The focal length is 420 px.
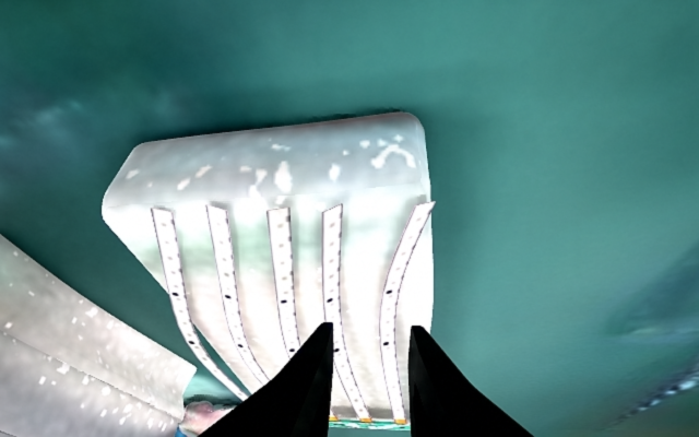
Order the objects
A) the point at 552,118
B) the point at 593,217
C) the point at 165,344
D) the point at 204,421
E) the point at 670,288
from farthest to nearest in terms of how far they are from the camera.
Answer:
the point at 204,421, the point at 165,344, the point at 670,288, the point at 593,217, the point at 552,118

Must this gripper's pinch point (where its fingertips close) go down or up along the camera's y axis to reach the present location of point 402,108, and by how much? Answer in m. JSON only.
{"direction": "up", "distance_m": 0.080}

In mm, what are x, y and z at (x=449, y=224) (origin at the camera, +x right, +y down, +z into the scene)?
(55, 3, 234)

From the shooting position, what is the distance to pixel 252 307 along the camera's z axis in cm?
23.1

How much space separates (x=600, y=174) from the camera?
20.1 centimetres

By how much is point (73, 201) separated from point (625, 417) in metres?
0.55

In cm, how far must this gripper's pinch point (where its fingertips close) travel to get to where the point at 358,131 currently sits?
9.2

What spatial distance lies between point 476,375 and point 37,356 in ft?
1.13

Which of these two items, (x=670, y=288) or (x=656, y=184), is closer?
(x=656, y=184)

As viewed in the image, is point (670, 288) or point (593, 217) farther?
point (670, 288)

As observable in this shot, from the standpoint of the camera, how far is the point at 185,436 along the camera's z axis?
53.5cm

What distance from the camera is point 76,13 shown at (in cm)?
15.7

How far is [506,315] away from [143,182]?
0.25 meters

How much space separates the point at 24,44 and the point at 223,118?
7.9 centimetres

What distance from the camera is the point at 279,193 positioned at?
0.542 feet

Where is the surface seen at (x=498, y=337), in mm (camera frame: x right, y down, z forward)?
(117, 93, 331)

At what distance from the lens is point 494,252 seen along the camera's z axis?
25.1cm

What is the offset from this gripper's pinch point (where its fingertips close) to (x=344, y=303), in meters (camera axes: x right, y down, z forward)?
(-0.009, 0.011, 0.108)

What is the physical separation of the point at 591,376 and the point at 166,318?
0.37 metres

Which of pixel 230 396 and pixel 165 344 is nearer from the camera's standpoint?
pixel 165 344

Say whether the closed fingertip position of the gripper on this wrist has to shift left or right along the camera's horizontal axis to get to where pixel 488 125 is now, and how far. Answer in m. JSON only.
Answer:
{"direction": "right", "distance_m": 0.054}

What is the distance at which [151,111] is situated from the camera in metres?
0.19

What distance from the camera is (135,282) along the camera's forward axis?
0.30 meters

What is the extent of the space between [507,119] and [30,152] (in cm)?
23.0

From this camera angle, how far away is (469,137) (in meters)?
0.19

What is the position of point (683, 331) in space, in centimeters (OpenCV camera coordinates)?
(24.3, 8.2, 30.8)

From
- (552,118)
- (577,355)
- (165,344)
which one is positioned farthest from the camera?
(165,344)
